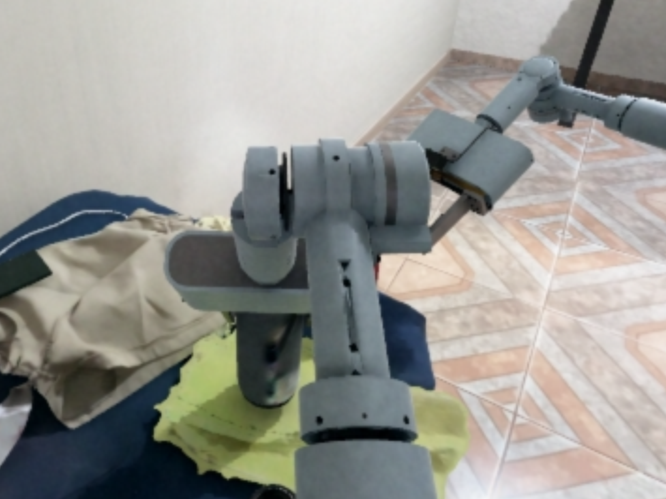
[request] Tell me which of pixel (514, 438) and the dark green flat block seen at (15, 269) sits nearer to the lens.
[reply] The dark green flat block seen at (15, 269).
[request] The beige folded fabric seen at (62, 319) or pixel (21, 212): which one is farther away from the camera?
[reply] Pixel (21, 212).
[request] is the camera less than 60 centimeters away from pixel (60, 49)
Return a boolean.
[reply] False
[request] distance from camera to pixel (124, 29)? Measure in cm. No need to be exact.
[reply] Approximately 103 centimeters.
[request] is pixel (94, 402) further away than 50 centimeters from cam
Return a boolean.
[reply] True
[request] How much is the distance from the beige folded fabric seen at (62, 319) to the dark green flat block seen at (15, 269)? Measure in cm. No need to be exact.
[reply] Approximately 12 centimeters.
